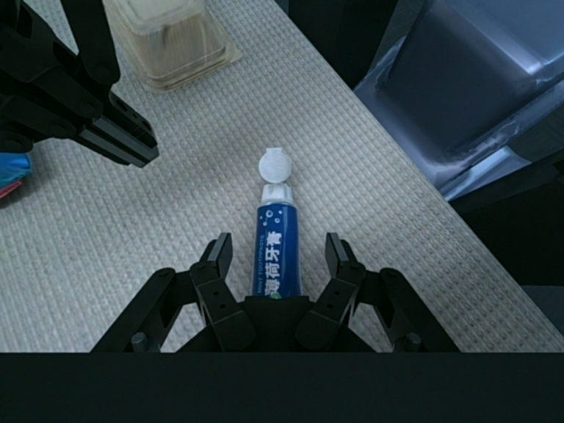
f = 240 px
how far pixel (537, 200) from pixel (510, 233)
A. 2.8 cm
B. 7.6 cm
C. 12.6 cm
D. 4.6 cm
B.

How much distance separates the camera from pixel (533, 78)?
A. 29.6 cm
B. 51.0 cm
A.

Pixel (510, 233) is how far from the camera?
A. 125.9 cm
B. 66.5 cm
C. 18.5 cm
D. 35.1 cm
D.

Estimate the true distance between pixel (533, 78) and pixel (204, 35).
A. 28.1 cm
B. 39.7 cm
B.

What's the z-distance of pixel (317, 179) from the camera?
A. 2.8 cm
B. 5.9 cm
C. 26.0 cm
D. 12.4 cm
C.

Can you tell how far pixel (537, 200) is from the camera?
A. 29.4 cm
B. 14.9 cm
A.

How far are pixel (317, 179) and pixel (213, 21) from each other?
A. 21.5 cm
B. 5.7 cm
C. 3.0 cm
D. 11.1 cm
A.

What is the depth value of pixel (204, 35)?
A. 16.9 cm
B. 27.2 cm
B.

